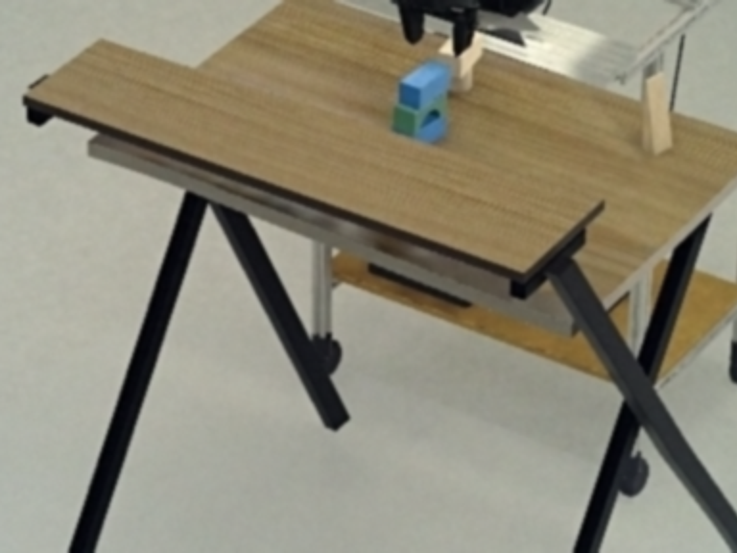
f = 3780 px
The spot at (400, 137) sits 4.04m from the camera.
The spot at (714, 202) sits 4.20m from the camera.
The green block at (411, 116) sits 4.23m from the camera.
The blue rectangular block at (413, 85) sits 4.22m from the camera.
